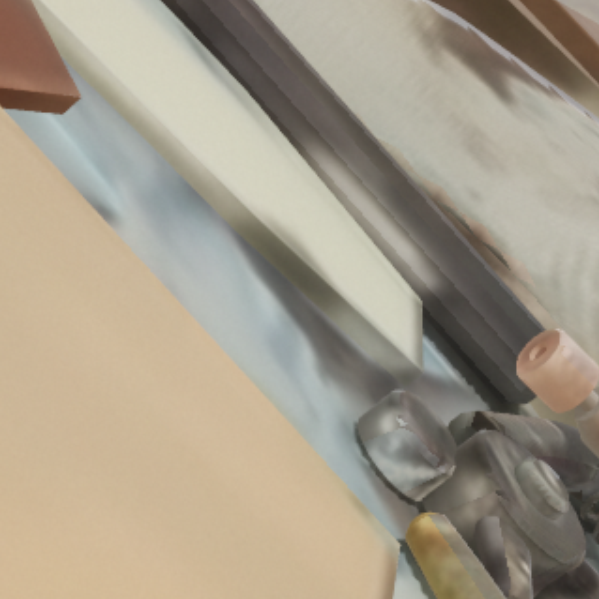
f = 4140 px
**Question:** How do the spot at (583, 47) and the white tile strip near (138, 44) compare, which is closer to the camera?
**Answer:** white tile strip near (138, 44)

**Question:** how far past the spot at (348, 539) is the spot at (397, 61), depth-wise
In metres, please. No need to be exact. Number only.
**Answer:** 0.14

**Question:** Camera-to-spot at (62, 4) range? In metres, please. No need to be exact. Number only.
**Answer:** 0.64

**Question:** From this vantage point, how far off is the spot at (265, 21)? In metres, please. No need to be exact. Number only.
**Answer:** 0.68

